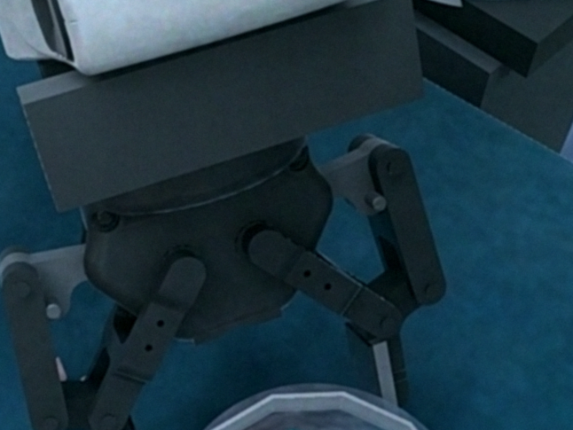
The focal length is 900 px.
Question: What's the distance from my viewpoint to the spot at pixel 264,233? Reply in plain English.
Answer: 27.8cm.

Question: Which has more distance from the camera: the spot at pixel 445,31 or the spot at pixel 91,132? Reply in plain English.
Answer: The spot at pixel 445,31 is deeper.

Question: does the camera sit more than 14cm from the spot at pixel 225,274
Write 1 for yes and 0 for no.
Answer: 1

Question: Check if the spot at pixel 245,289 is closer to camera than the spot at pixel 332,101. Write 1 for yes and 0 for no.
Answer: 0

